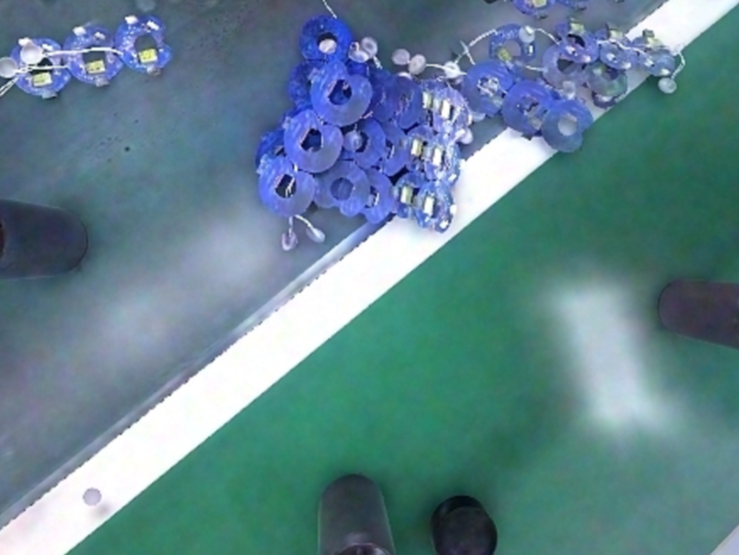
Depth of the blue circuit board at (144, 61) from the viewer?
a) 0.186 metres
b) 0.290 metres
b
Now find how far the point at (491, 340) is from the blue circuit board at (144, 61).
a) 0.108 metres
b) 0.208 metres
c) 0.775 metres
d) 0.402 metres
d
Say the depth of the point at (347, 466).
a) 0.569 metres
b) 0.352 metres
b
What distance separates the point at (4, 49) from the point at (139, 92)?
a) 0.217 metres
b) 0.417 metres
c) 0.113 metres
c
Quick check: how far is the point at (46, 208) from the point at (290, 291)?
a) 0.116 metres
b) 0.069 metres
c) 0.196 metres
c
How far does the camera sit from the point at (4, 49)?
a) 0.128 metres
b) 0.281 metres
b
